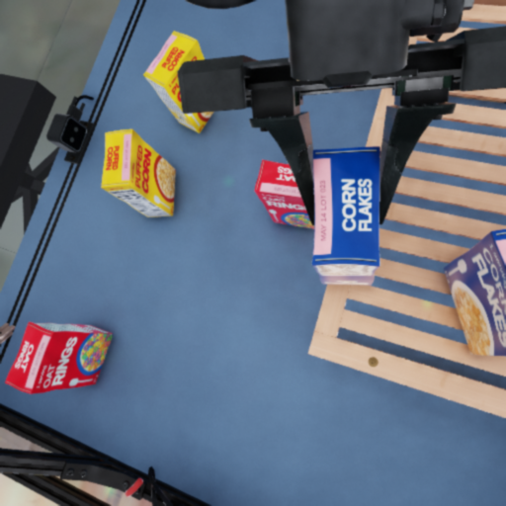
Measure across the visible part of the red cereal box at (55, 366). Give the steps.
True size: about 8.8 cm
Edges: (47, 391), (71, 324)
Apparent size = sqrt((71 - 47)^2 + (391 - 324)^2) = 71 px
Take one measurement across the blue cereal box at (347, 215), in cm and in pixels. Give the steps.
True size: about 3.7 cm
Edges: (314, 215), (379, 215)
Apparent size = 379 - 314 = 65 px
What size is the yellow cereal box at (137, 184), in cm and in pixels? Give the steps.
True size: about 10.2 cm
Edges: (136, 210), (141, 138)
Apparent size = sqrt((141 - 136)^2 + (210 - 138)^2) = 72 px
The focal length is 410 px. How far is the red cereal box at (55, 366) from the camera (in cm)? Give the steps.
Distance = focal length * true size / apparent size = 410 * 8.8 / 71 = 50.8 cm
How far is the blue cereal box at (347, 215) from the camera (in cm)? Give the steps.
Distance = focal length * true size / apparent size = 410 * 3.7 / 65 = 23.3 cm
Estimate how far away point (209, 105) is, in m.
0.226
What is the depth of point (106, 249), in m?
0.626
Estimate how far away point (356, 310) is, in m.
0.522
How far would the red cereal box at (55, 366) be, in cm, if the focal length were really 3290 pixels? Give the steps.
Distance = focal length * true size / apparent size = 3290 * 8.8 / 71 = 407.8 cm
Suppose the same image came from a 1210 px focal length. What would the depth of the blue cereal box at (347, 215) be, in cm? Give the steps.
Distance = focal length * true size / apparent size = 1210 * 3.7 / 65 = 68.9 cm
